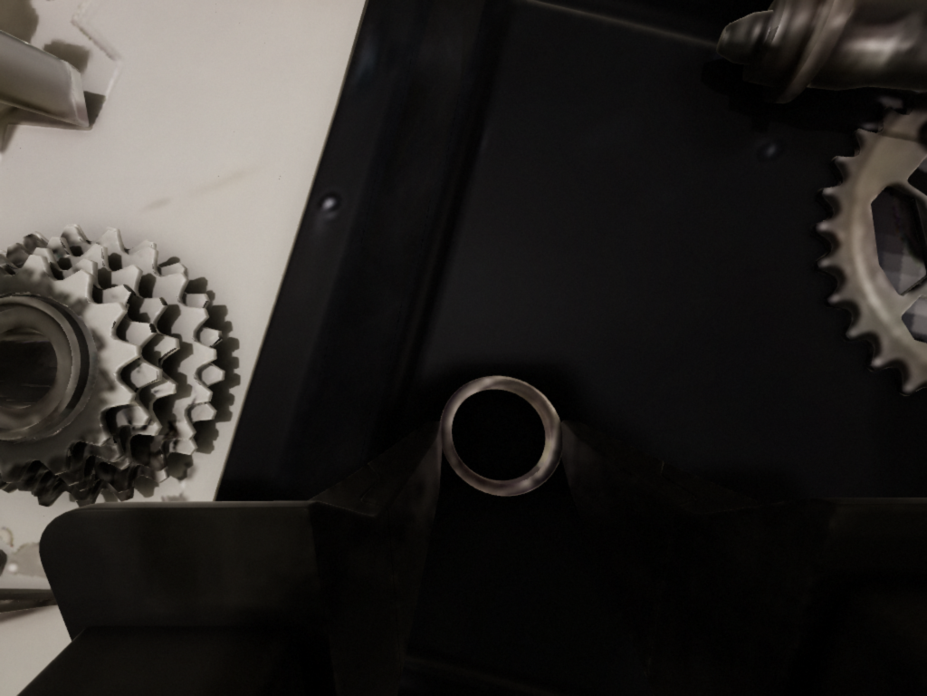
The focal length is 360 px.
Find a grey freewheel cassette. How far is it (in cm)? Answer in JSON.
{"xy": [66, 316], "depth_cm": 9.9}
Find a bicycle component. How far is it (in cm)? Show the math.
Location: (40, 85)
Edge pixels: (34, 112), (51, 54)
Size in the image = √((51 - 34)² + (112 - 54)²) = 60 px
Actual size ≈ 2.2 cm
Distance = focal length × actual size / size in the image = 360 × 2.2 / 60 = 13.2 cm
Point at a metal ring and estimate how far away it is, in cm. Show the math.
Location: (540, 478)
Edge pixels: (501, 376), (501, 495)
Size in the image = 495 - 376 = 119 px
Actual size ≈ 3.5 cm
Distance = focal length × actual size / size in the image = 360 × 3.5 / 119 = 10.6 cm
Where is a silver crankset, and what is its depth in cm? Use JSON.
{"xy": [897, 150], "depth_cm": 12.5}
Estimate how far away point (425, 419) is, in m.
0.121
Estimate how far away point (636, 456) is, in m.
0.078
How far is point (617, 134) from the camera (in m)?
0.128
